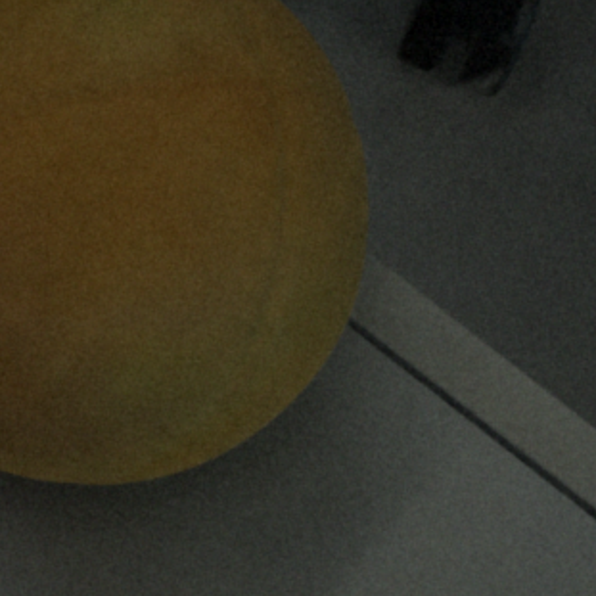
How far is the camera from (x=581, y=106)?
1.312 m

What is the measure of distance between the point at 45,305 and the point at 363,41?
1.020 metres

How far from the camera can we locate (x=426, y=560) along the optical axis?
0.351 meters

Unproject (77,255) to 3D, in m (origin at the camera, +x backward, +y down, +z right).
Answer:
(-0.295, -0.005, -0.024)

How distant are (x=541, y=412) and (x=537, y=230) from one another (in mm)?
931

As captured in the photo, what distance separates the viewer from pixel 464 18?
4.161 ft

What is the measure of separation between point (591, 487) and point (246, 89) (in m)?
0.085

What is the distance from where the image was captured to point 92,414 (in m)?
0.305

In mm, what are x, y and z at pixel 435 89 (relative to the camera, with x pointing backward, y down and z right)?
(-1304, -101, 67)

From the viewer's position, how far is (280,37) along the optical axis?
311mm

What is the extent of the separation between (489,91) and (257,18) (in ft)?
3.206

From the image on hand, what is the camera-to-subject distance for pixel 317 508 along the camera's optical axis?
352mm

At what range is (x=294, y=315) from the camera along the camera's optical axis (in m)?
0.308

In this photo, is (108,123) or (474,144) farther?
(474,144)

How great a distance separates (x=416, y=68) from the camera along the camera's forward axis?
4.250 feet
